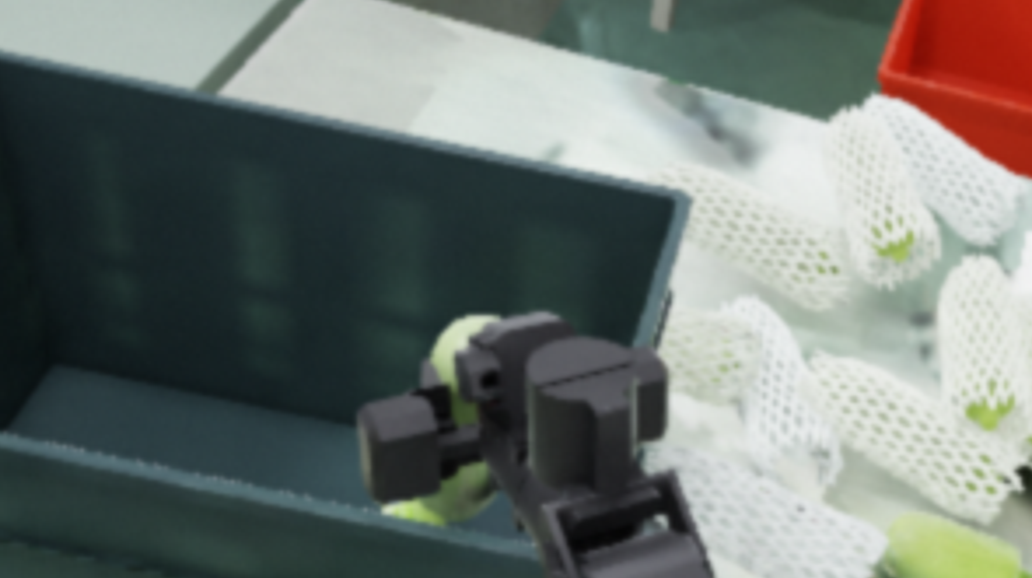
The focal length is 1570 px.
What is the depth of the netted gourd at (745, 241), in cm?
165.1
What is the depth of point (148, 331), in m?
1.484
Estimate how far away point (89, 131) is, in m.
1.337
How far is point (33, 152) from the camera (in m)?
1.362
